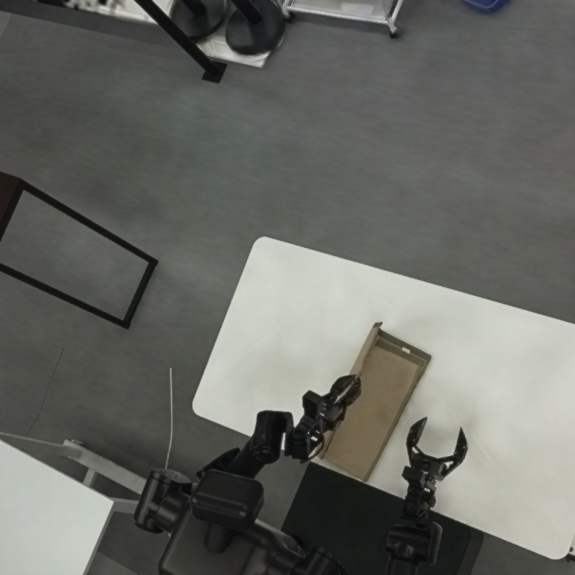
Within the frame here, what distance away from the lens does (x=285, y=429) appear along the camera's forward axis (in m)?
2.454

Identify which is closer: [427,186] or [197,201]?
[427,186]

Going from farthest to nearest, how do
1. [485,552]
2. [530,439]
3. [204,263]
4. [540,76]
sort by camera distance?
[204,263], [540,76], [485,552], [530,439]

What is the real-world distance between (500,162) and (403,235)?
46.1cm

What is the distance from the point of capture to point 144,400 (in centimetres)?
393.3

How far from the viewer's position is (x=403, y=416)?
103.82 inches

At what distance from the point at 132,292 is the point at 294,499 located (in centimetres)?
135.3

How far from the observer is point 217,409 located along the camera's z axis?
288.2 cm

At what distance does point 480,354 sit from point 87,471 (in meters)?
2.024

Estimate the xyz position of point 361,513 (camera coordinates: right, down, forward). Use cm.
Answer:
(24.6, 74.8, 309.0)

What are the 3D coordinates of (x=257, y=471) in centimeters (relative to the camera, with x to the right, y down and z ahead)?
(-8.0, 48.6, 247.3)

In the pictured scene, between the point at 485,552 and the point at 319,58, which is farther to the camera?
the point at 319,58

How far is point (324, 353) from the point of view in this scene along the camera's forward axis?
278.6 centimetres

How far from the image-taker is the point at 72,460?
13.111 feet

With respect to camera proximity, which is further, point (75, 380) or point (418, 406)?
point (75, 380)

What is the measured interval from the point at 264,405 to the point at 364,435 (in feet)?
1.101

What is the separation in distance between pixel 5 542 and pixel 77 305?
101.0 centimetres

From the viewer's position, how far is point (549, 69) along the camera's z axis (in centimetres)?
360.7

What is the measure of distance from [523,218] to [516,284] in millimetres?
253

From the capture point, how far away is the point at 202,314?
393.5cm

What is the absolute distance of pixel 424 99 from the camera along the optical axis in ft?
12.438

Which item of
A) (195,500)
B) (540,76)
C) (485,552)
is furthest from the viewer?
(540,76)

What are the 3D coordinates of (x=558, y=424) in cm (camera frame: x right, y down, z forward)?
(71.2, 36.1, 246.1)
